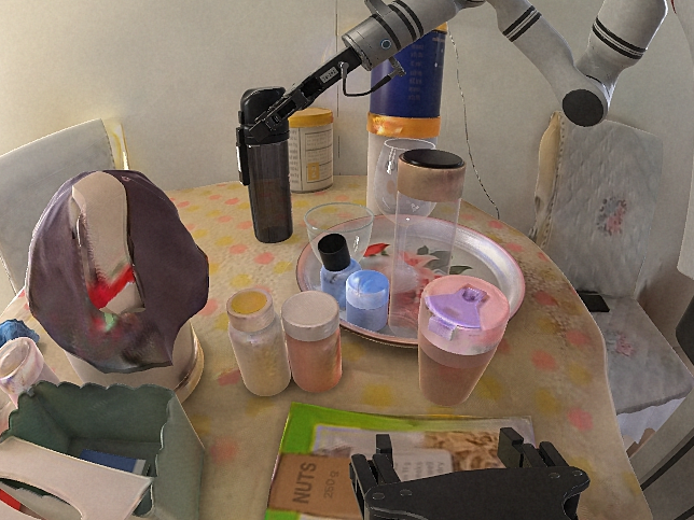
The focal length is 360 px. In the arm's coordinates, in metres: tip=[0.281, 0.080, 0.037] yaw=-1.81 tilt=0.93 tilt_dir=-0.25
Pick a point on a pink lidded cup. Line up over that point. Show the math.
Pink lidded cup: pixel (456, 374)
Going straight down, the gripper lands at: (422, 504)
Error right in the image: about 0.035 m
Error up in the image: about 0.099 m
Image right, in the arm's axes = (cos(yaw), sin(yaw)) = (cos(-1.81), sin(-1.81)) = (-0.237, -0.972)
Image up, in the arm's axes = (-sin(yaw), cos(yaw)) = (0.972, -0.237)
Move = error right * image right + error up * image up = 0.035 * (-0.237, -0.972) + 0.099 * (0.972, -0.237) = (0.088, -0.057) m
New position = tip + move = (0.281, 0.080) + (0.088, -0.057) = (0.369, 0.023) m
Distance to move = sqrt(0.088^2 + (-0.057)^2) = 0.105 m
Lined up before moving (within 0.02 m)? 0.105 >= 0.02, so no
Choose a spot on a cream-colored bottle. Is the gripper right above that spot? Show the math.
Cream-colored bottle: pixel (261, 369)
Going straight down, the gripper lands at: (422, 504)
Error right in the image: about -0.139 m
Error up in the image: about 0.117 m
Image right, in the arm's axes = (cos(yaw), sin(yaw)) = (cos(-1.81), sin(-1.81)) = (-0.237, -0.972)
Image up, in the arm's axes = (-sin(yaw), cos(yaw)) = (0.972, -0.237)
Move = error right * image right + error up * image up = -0.139 * (-0.237, -0.972) + 0.117 * (0.972, -0.237) = (0.147, 0.107) m
New position = tip + move = (0.281, 0.080) + (0.147, 0.107) = (0.428, 0.187) m
Distance to move = sqrt(0.147^2 + 0.107^2) = 0.182 m
Lined up (within 0.02 m)? 0.182 >= 0.02, so no
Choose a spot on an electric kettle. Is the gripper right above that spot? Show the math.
Electric kettle: pixel (105, 191)
Going straight down, the gripper lands at: (422, 504)
Error right in the image: about -0.246 m
Error up in the image: about 0.124 m
Image right, in the arm's axes = (cos(yaw), sin(yaw)) = (cos(-1.81), sin(-1.81)) = (-0.237, -0.972)
Image up, in the arm's axes = (-sin(yaw), cos(yaw)) = (0.972, -0.237)
Move = error right * image right + error up * image up = -0.246 * (-0.237, -0.972) + 0.124 * (0.972, -0.237) = (0.179, 0.210) m
New position = tip + move = (0.281, 0.080) + (0.179, 0.210) = (0.460, 0.290) m
Distance to move = sqrt(0.179^2 + 0.210^2) = 0.276 m
Lined up (within 0.02 m)? 0.276 >= 0.02, so no
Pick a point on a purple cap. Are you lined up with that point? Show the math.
Purple cap: pixel (165, 264)
Going straight down, the gripper lands at: (422, 504)
Error right in the image: about -0.210 m
Error up in the image: about 0.131 m
Image right, in the arm's axes = (cos(yaw), sin(yaw)) = (cos(-1.81), sin(-1.81)) = (-0.237, -0.972)
Image up, in the arm's axes = (-sin(yaw), cos(yaw)) = (0.972, -0.237)
Move = error right * image right + error up * image up = -0.210 * (-0.237, -0.972) + 0.131 * (0.972, -0.237) = (0.177, 0.173) m
New position = tip + move = (0.281, 0.080) + (0.177, 0.173) = (0.458, 0.253) m
Distance to move = sqrt(0.177^2 + 0.173^2) = 0.248 m
Lined up (within 0.02 m)? 0.248 >= 0.02, so no
